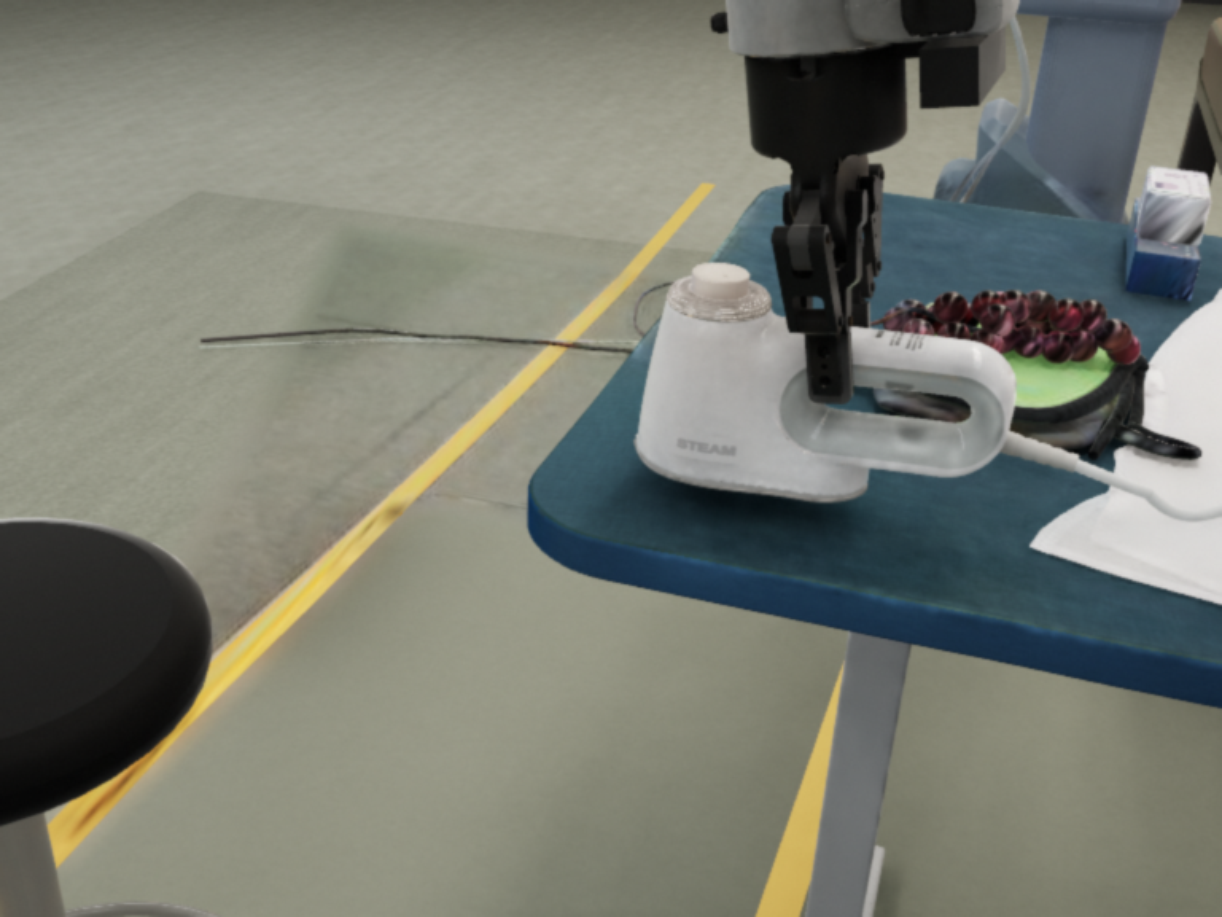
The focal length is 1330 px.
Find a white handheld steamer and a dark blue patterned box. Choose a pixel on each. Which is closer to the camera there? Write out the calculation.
White handheld steamer: pixel (758, 421), depth ~ 69.6 cm
Dark blue patterned box: pixel (1178, 265), depth ~ 103.9 cm
Compare the depths: 69.6 < 103.9
Closer: white handheld steamer
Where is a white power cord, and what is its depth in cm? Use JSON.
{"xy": [1173, 511], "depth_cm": 67.1}
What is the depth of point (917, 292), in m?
1.04
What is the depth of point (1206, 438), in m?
0.83
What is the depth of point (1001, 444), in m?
0.66
